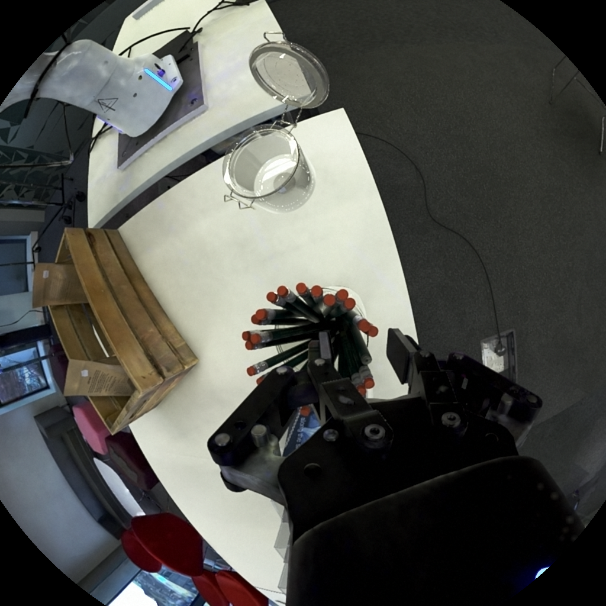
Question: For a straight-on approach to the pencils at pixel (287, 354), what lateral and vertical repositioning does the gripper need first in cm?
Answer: Move 5.2 cm left and 2.7 cm down to align with the pencils at pixel (287, 354).

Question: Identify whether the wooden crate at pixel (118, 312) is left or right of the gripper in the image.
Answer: Hmm, left.

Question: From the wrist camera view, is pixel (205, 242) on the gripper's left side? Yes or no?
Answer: Yes.

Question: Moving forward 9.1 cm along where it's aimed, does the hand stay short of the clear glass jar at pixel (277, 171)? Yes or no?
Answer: Yes.

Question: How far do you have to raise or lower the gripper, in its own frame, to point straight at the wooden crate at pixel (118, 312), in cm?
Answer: In the gripper's frame, the vertical correction needed to align with the wooden crate at pixel (118, 312) is 3.5 cm down.

